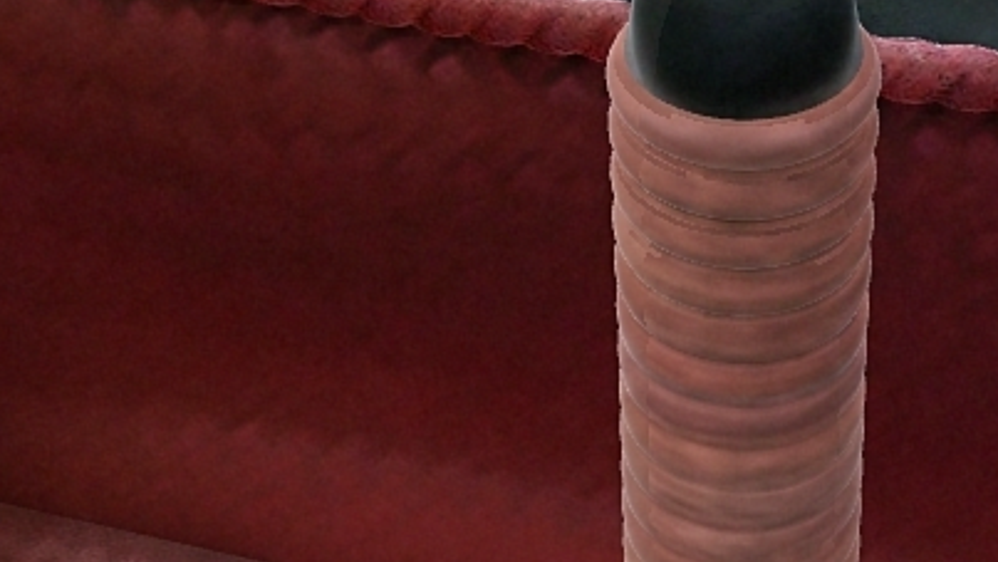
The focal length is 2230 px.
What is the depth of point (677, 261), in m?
0.220
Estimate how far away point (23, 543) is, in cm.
58.1
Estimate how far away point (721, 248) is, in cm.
21.6
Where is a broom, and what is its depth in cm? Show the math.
Position in the image: (761, 454)
Edge pixels: (609, 138), (876, 138)
Size in pixels = 876 - 609 = 267 px
Real size: about 2.6 cm
Depth = focal length * real size / size in pixels = 2230 * 2.6 / 267 = 21.7 cm
